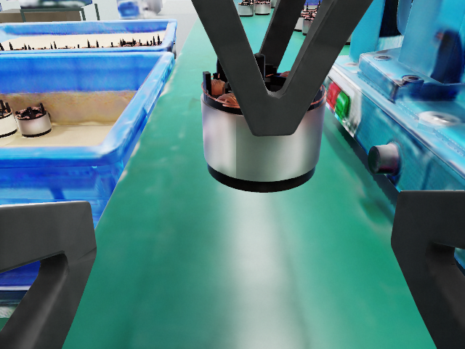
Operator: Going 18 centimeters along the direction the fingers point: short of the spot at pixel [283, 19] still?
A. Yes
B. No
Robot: B
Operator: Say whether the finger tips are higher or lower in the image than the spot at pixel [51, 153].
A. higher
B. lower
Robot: B
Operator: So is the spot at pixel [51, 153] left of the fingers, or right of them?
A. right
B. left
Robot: B
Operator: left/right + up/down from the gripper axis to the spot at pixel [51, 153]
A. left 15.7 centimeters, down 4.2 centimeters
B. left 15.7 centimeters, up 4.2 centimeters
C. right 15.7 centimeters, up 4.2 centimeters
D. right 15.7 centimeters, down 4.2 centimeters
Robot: A
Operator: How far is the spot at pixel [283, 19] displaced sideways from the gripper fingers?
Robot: right 1.9 centimeters
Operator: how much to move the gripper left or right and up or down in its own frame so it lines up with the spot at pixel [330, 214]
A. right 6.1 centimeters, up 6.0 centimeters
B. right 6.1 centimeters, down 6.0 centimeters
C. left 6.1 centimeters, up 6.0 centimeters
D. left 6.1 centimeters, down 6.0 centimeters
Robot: B
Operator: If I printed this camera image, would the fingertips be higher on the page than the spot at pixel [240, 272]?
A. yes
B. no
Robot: A
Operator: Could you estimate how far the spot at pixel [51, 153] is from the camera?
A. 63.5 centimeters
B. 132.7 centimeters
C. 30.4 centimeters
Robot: C
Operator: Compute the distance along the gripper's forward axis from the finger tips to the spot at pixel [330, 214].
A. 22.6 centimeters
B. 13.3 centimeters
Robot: B
